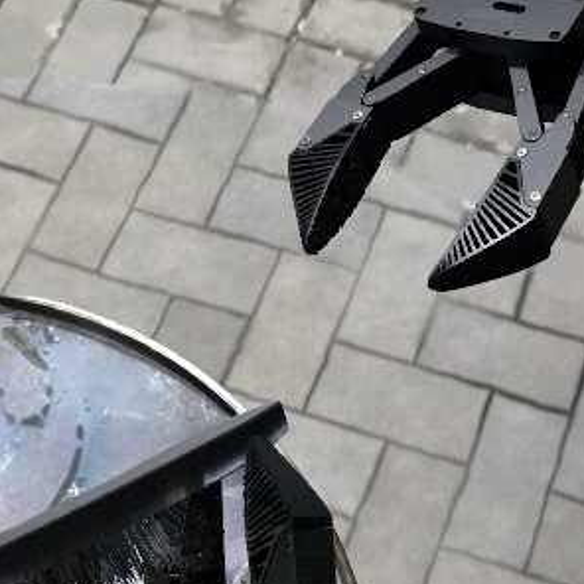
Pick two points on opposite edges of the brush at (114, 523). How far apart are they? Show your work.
Physical span ≈ 4.4 cm
Endpoints: (95, 485), (143, 581)
Span in the image = √((143 - 95)² + (581 - 485)²) = 107 px
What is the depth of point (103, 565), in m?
0.580
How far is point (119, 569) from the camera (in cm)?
59.1
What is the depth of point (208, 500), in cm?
68.2
